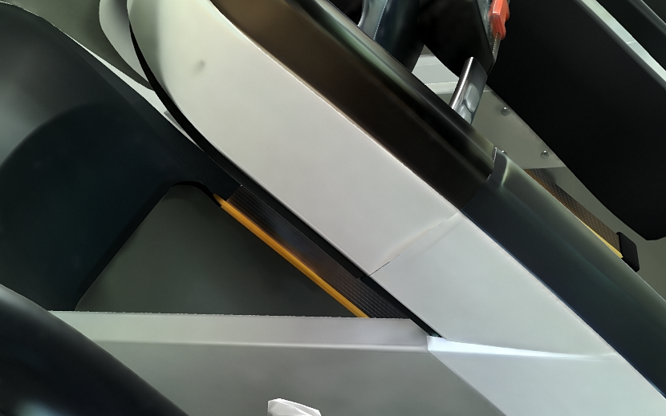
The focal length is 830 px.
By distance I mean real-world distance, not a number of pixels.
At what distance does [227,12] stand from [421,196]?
0.30m

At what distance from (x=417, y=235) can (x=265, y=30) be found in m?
0.30

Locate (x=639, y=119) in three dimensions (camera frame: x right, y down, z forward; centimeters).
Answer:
(63.3, -18.4, 172.5)

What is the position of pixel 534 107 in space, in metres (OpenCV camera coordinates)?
(0.427, -0.215, 1.765)

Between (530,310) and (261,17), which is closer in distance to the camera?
(261,17)

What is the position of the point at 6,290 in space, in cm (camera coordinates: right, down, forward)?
(-17.9, 4.5, 44.9)

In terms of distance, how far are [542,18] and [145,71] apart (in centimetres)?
93.0

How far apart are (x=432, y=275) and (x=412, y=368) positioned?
0.18m

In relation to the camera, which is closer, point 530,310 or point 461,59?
point 530,310

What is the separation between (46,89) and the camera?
5.800 feet

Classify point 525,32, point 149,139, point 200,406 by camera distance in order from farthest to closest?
point 149,139
point 525,32
point 200,406

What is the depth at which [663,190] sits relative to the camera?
5.909ft

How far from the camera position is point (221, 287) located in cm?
185.1

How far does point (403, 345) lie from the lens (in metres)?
1.13

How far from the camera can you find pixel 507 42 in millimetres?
1705

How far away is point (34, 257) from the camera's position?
1.55 metres

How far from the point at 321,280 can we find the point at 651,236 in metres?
0.78

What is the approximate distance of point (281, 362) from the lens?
1189 mm

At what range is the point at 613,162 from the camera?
1789 mm

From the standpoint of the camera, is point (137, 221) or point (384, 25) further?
point (137, 221)

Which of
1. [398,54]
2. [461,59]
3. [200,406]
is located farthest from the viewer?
[200,406]

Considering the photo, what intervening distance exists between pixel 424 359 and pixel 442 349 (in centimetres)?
3.8

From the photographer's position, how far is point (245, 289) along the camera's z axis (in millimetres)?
1893
